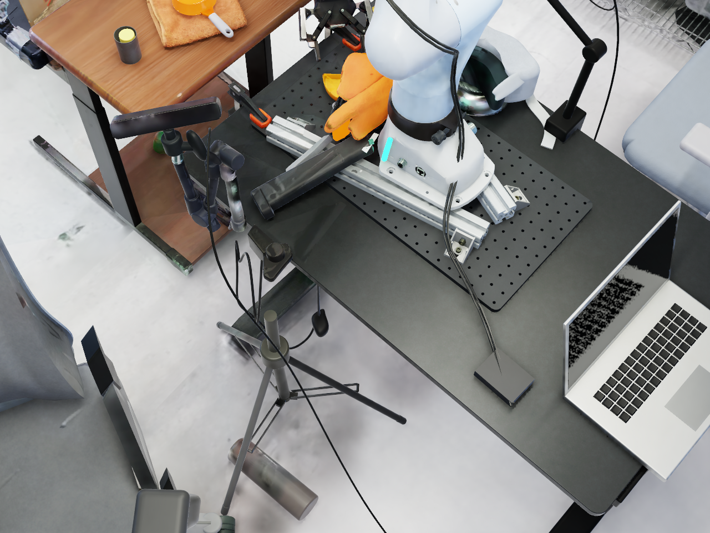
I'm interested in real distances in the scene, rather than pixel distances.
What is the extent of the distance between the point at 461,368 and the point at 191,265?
102.4 centimetres

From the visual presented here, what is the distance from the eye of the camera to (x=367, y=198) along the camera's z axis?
179.7cm

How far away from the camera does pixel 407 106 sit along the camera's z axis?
1.623 metres

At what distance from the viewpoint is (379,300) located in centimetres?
171.0

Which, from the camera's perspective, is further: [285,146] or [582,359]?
[285,146]

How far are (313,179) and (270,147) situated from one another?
0.151 m

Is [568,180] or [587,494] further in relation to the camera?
[568,180]

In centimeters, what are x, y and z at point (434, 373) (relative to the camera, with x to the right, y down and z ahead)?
(13.6, 18.3, 164.6)

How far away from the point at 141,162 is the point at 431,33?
137.1 centimetres

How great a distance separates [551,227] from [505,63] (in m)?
0.322

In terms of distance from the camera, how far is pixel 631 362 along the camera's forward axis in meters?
1.649

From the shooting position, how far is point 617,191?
72.19 inches

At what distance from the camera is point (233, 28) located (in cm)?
192.1

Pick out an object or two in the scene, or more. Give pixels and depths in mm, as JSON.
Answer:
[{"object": "dark grey bar", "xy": [322, 165], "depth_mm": 1760}, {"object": "laptop", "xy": [647, 371], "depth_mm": 1642}, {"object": "orange toy pan", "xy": [182, 6], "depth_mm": 1904}, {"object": "grey cylinder", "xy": [129, 49], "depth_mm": 1852}]

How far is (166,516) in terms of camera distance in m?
1.593

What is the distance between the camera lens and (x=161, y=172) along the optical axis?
2.605 m

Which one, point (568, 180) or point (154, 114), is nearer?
point (154, 114)

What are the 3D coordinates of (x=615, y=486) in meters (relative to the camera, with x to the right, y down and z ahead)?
(0.421, 0.356, 1.562)
